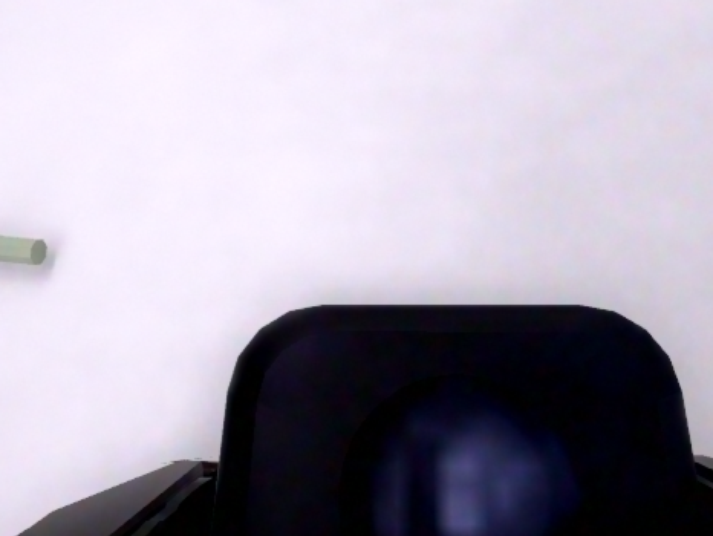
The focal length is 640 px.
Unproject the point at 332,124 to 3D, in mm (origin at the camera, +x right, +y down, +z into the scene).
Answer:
(-4, -22, 97)

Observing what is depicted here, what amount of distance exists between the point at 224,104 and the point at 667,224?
68mm

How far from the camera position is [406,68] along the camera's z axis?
3.94 inches

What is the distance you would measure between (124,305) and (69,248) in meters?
0.012

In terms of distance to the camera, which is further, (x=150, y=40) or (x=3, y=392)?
(x=150, y=40)

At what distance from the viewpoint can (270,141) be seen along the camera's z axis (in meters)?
0.096

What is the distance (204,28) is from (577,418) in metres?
0.084

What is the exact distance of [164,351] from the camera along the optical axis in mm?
85

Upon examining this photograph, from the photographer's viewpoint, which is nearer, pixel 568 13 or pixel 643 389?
pixel 643 389

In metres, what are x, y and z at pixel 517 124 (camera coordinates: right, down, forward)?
(0.025, -0.022, 0.095)

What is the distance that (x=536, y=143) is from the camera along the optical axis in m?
0.093

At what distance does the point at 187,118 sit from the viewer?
9.9 centimetres

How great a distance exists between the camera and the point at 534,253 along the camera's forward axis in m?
0.087

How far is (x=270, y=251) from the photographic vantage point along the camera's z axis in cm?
8.9

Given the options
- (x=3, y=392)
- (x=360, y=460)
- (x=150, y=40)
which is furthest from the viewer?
(x=150, y=40)

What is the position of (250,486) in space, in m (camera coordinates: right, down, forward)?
(-0.010, 0.021, 0.063)

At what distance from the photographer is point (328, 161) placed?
0.310ft

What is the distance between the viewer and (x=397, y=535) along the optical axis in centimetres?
5.9

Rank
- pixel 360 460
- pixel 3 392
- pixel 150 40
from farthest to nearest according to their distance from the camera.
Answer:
1. pixel 150 40
2. pixel 3 392
3. pixel 360 460

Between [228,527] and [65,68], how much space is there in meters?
0.078

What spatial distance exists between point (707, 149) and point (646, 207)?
0.048 feet

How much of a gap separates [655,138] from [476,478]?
0.199 feet
